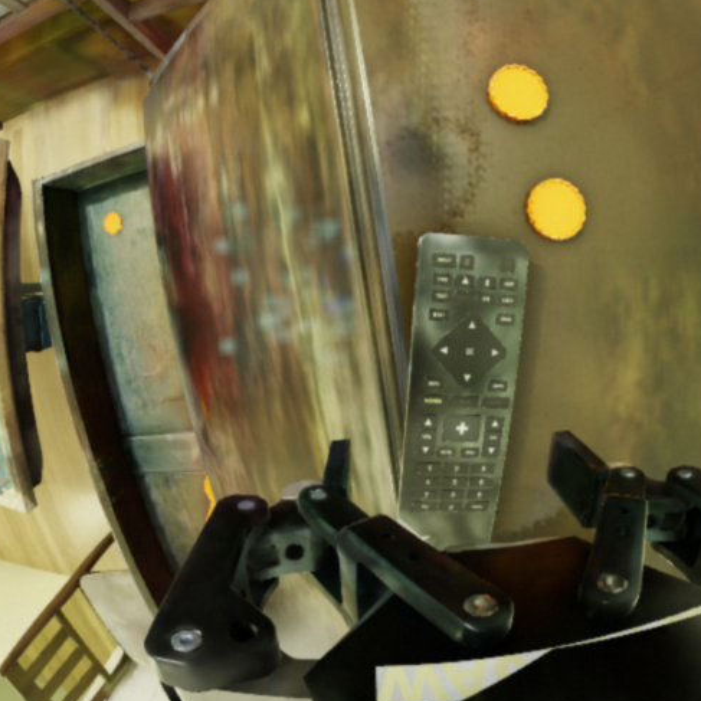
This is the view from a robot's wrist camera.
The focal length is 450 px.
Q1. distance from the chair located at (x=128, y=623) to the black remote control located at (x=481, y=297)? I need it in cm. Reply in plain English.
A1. It comes to 138.1 centimeters.

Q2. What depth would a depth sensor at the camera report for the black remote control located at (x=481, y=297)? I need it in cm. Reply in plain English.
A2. It's 19.4 centimeters away.

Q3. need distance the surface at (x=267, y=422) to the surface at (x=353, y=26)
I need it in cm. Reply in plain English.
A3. approx 28.2 centimeters

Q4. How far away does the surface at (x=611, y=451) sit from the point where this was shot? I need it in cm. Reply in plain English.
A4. About 23.4 centimeters from the camera.

